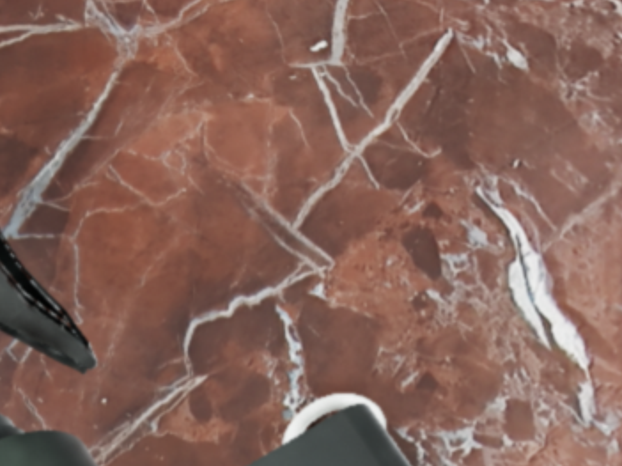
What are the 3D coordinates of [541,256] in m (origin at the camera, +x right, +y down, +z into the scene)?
(0.098, 0.010, 0.942)

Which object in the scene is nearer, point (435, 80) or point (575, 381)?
point (575, 381)

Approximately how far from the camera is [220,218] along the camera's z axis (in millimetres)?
934

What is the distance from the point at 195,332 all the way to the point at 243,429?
0.163 ft

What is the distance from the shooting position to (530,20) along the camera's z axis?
3.373 ft

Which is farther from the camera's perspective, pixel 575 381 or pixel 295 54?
pixel 295 54

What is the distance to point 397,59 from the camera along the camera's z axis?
1.003 m

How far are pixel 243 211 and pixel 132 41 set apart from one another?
0.106 meters

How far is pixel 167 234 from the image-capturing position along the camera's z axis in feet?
3.035

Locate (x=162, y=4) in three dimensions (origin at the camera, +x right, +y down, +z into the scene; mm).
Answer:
(-68, -104, 1006)

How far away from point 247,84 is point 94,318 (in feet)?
0.480

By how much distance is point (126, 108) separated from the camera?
96.5 centimetres

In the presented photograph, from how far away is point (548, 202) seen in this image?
96.1 cm

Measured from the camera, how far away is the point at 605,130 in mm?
991

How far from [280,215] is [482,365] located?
0.109m

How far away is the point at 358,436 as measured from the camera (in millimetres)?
564

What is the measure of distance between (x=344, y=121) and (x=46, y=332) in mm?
323

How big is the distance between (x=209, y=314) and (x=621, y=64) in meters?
0.243

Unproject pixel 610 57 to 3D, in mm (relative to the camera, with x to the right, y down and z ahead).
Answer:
(137, -80, 1019)

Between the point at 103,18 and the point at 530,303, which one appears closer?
the point at 530,303

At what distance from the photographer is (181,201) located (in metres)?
0.937
